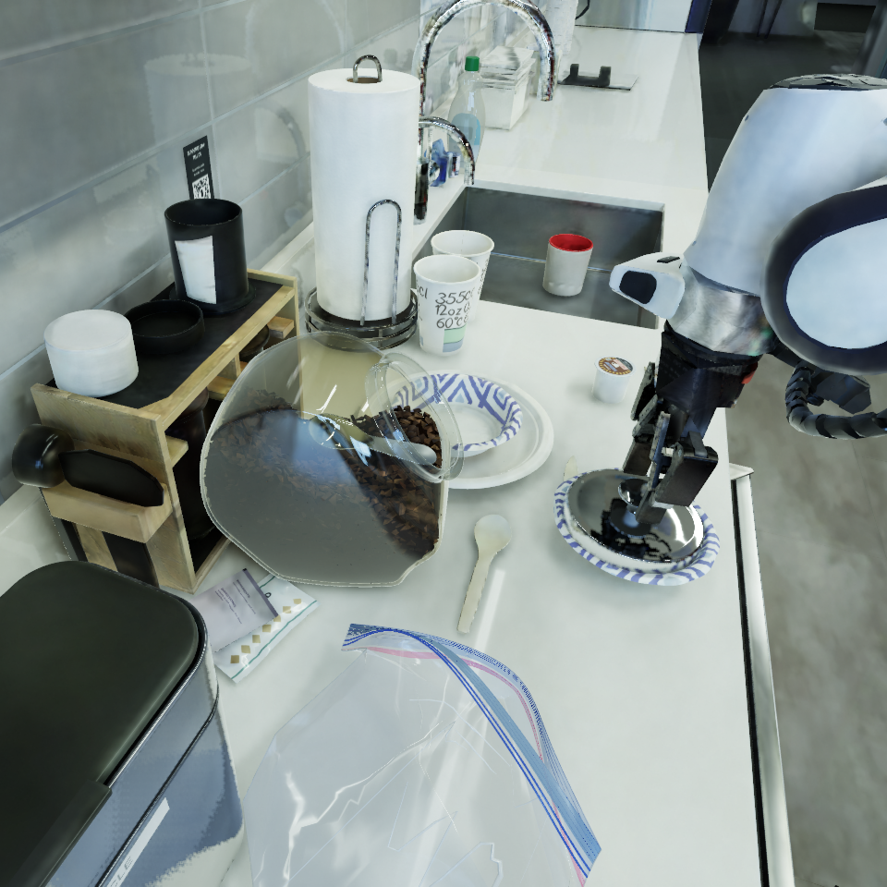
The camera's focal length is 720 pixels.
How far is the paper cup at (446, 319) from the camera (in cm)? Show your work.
Physical size ≈ 13.6 cm
Edge pixels: (446, 255), (446, 355)
Apparent size = 355 - 255 = 100 px
Depth = focal length · physical size / apparent size = 720 · 13.6 / 100 = 97.9 cm
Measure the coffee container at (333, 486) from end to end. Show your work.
Physical size ≈ 22.5 cm
Edge pixels: (296, 582), (365, 342)
Apparent size = √((365 - 296)² + (582 - 342)²) = 250 px
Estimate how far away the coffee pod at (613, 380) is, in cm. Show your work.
Physical size ≈ 6.1 cm
Edge pixels: (612, 403), (616, 355)
Apparent size = √((616 - 612)² + (403 - 355)²) = 48 px
Depth = focal length · physical size / apparent size = 720 · 6.1 / 48 = 91.5 cm
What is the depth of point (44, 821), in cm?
28.8
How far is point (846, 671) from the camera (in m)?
1.599
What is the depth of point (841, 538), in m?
1.925
